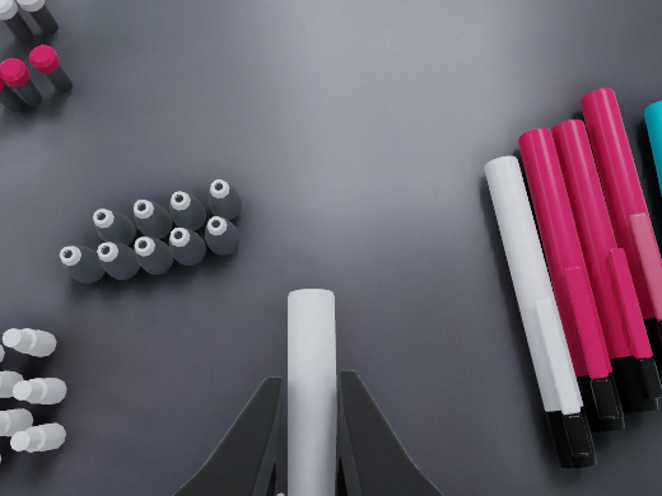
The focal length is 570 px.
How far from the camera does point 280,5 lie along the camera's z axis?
0.183 metres

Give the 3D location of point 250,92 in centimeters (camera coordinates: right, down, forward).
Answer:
(-2.5, -4.8, 17.5)

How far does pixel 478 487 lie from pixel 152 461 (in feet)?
0.276

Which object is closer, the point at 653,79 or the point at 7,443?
the point at 7,443

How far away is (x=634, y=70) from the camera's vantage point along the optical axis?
0.183 meters

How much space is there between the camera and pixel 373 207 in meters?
0.167

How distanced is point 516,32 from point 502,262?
0.077m

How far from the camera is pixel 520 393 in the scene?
0.156 m

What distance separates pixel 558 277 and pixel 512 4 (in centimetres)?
9.3

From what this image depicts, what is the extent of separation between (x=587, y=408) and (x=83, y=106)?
0.540 feet

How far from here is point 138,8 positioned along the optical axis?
0.180m

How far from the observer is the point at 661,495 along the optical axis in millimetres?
151

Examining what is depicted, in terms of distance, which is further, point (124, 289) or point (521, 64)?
point (521, 64)

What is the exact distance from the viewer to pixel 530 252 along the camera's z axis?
15.5cm

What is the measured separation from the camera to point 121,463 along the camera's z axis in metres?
0.146

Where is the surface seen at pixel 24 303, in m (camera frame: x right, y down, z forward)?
(-0.083, 0.015, 0.156)

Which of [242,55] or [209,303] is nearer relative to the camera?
[209,303]

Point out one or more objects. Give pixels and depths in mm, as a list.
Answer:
- button (46,56): 156 mm
